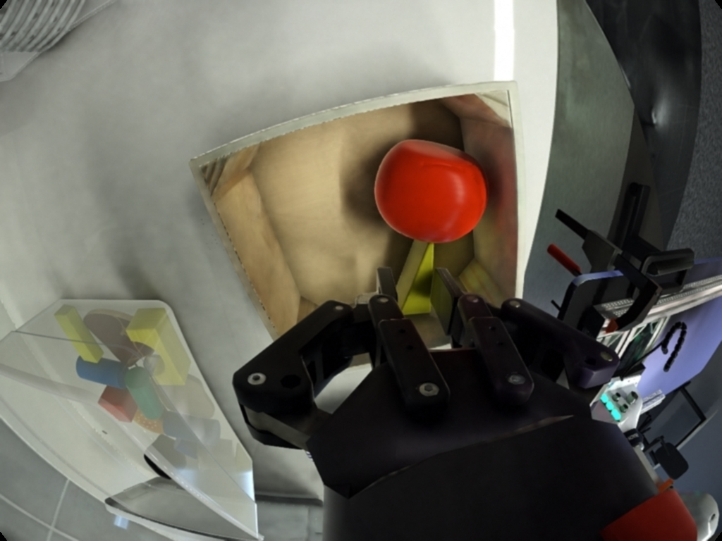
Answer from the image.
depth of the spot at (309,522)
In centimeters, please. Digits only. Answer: 36.9
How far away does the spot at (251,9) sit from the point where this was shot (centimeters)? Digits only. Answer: 11.7
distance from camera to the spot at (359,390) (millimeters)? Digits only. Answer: 83
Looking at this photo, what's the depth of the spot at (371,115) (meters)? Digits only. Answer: 0.151
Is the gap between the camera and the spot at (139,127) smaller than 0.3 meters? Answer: Yes
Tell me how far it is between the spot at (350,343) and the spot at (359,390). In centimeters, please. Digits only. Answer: 3.9
